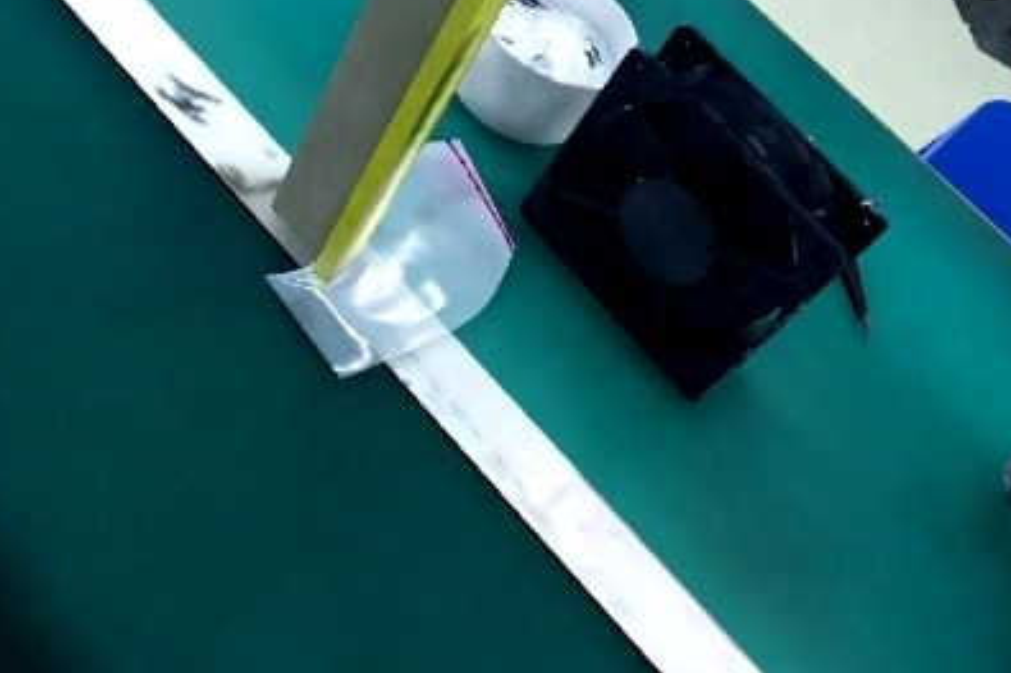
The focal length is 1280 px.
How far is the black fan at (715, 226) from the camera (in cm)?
53.7
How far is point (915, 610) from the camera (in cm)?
55.9
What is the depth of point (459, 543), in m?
0.50
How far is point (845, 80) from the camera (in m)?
2.12
